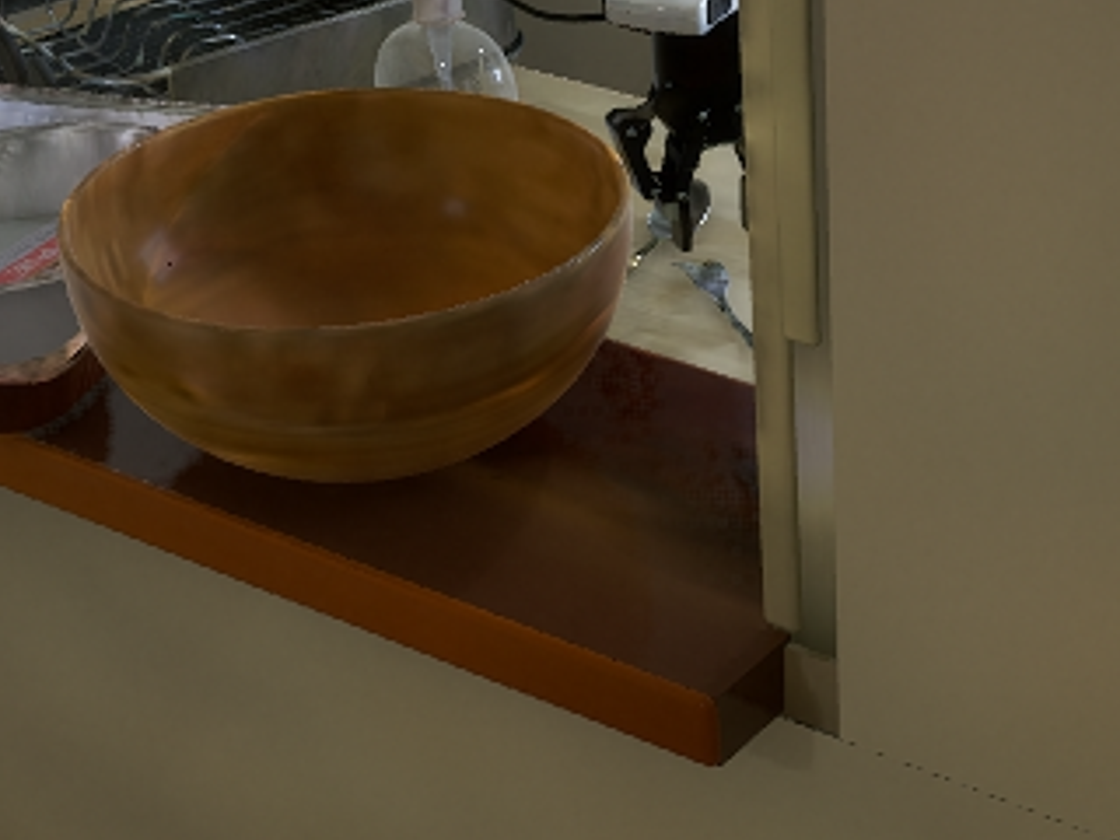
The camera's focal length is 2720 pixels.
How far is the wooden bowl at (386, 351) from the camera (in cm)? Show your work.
Real size ≈ 26.1 cm
Edges: (66, 285), (623, 285)
Size in the image = 623 − 66 = 557 px
Distance = focal length × real size ÷ size in the image = 2720 × 26.1 ÷ 557 = 127.5 cm
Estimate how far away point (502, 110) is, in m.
1.437
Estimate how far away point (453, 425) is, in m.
1.274
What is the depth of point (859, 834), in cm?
126.6
